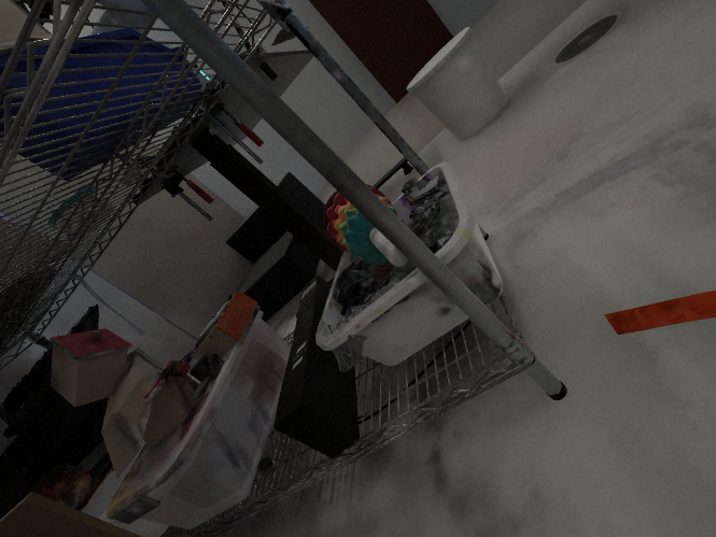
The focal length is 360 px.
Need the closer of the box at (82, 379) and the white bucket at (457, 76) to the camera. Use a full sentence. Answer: Looking at the box at (82, 379) and the white bucket at (457, 76), what sits nearer the lens is the box.
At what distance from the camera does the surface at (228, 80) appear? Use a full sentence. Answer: The scene depth at the surface at (228, 80) is 33.4 cm.
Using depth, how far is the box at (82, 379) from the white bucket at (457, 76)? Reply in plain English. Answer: Straight-line distance, the box at (82, 379) to the white bucket at (457, 76): 148.4 cm.
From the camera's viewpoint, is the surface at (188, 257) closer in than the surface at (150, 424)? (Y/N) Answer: N
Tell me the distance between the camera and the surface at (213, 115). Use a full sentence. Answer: From where the picture was taken, the surface at (213, 115) is about 102.5 cm away.
